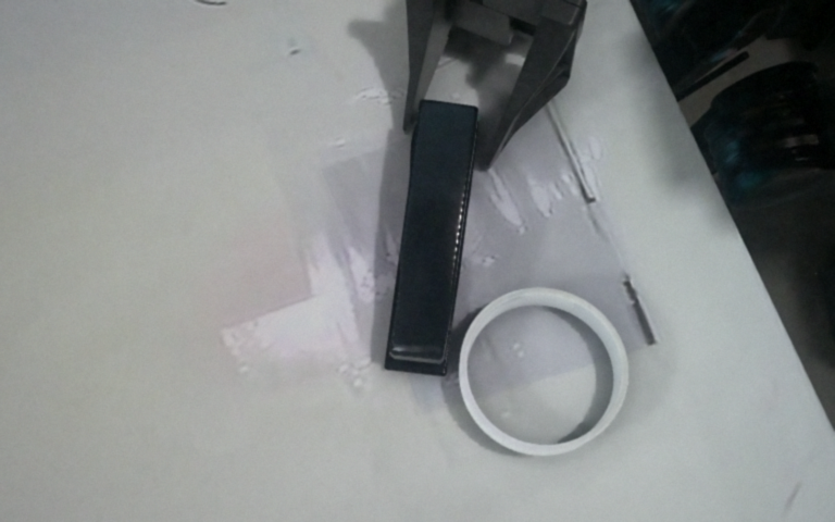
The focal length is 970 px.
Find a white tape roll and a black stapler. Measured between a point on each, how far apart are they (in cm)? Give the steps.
White tape roll: pixel (612, 342), depth ≈ 56.1 cm
Black stapler: pixel (450, 122), depth ≈ 56.2 cm
Gap across the image ≈ 15.8 cm
Depth gap = 56.2 - 56.1 = 0.1 cm
Total distance = √(gap across the image² + depth gap²) = √(15.8² + 0.1²) = 15.8 cm
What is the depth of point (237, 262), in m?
0.609
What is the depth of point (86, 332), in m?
0.601
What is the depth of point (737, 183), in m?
0.852
